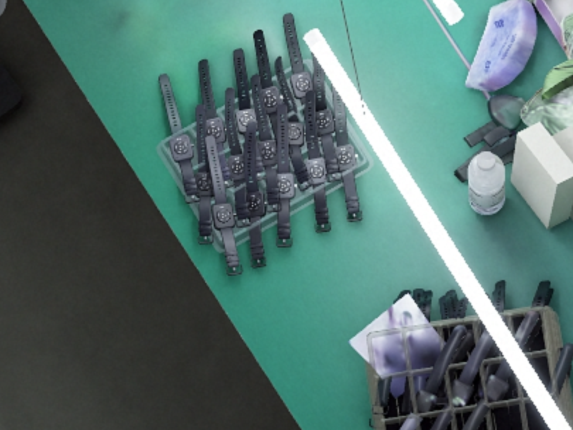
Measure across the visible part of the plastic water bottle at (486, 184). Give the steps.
True size ~ 5.9 cm
Opposite edges: (468, 184), (505, 184)
Apparent size = 505 - 468 = 37 px
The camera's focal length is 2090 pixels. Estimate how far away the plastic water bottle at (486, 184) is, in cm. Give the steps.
Distance = focal length * true size / apparent size = 2090 * 5.9 / 37 = 333.3 cm
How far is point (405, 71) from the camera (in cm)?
361.4
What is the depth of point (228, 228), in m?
3.55
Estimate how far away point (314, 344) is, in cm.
349.0
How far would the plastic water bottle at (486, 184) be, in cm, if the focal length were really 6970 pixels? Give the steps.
Distance = focal length * true size / apparent size = 6970 * 5.9 / 37 = 1111.4 cm
